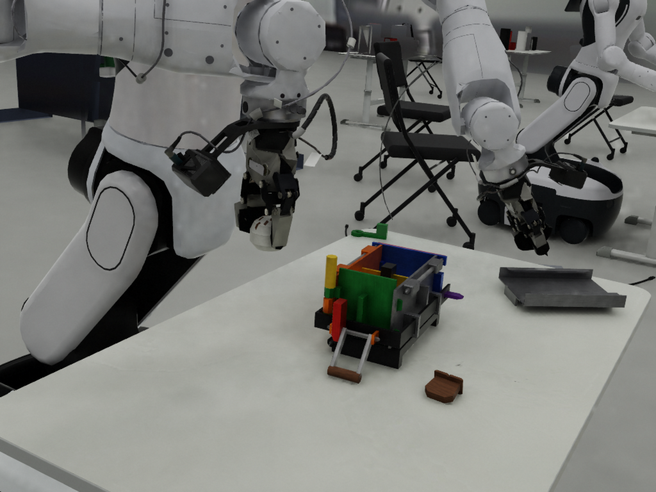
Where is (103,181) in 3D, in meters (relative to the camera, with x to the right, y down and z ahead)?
(-0.380, -0.109, 1.284)

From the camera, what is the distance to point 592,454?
206.1cm

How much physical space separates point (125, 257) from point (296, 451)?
59.2 cm

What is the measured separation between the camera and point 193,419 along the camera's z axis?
0.874 meters

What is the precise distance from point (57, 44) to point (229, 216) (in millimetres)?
594

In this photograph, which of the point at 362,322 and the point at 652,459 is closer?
the point at 362,322

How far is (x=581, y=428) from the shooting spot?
0.912 m

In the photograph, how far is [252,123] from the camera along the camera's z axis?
0.854 metres

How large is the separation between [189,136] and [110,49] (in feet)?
1.411

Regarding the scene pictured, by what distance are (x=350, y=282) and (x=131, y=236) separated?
437mm

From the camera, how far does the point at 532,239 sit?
1303 mm

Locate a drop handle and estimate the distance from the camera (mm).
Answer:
[354, 375], 977 mm

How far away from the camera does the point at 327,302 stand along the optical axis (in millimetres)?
1031

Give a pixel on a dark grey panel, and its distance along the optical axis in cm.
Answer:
[539,279], 135.2 cm

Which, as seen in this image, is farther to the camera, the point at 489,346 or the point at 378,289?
the point at 489,346

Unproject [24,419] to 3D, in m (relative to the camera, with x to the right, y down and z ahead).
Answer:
(-0.341, 0.195, 0.851)

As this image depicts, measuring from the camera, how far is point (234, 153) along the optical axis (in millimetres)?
1301

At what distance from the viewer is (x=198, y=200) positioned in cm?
125.3

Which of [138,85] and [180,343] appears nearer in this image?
[180,343]
